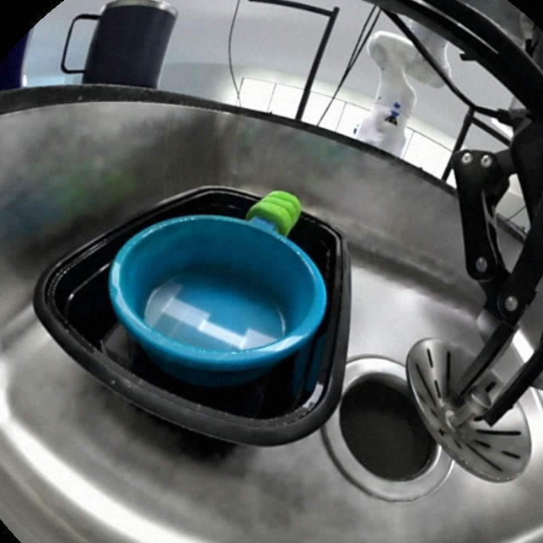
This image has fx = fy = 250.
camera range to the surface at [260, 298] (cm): 18.1
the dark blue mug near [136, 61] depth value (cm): 15.8
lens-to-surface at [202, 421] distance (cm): 6.3
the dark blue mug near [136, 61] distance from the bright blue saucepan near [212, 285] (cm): 23.1
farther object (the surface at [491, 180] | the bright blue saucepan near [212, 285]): bright blue saucepan near [212, 285]
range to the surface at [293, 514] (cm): 7.4
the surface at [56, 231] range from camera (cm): 12.3
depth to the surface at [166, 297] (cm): 15.9
